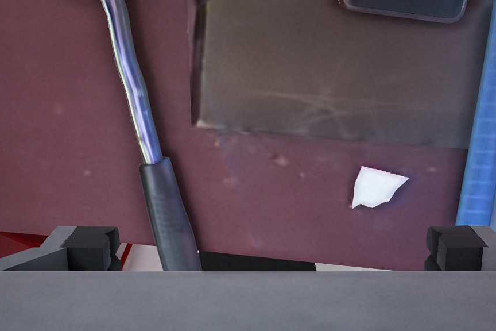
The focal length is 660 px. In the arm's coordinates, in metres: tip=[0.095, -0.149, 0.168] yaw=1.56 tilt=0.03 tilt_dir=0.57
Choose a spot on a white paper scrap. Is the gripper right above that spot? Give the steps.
White paper scrap: pixel (376, 183)
Spot straight below the gripper: (257, 88)
Gap right in the picture ≈ 0.075 m
Gap up in the picture ≈ -0.060 m
Picture right, in the arm's axes = (cos(yaw), sin(yaw)) = (cos(1.56), sin(1.56)) = (0.011, 1.000)
Picture up, in the arm's axes = (-sin(yaw), cos(yaw)) = (-1.000, 0.011)
Move = gap right × picture right + gap up × picture up = 0.075 × (0.011, 1.000) + (-0.060) × (-1.000, 0.011) = (0.061, 0.074) m
New position = tip + move = (0.095, -0.149) + (0.061, 0.074) = (0.156, -0.075) m
Length of the move = √(0.061² + 0.074²) = 0.096 m
Lined up (within 0.02 m)? 0.096 ≥ 0.02, so no
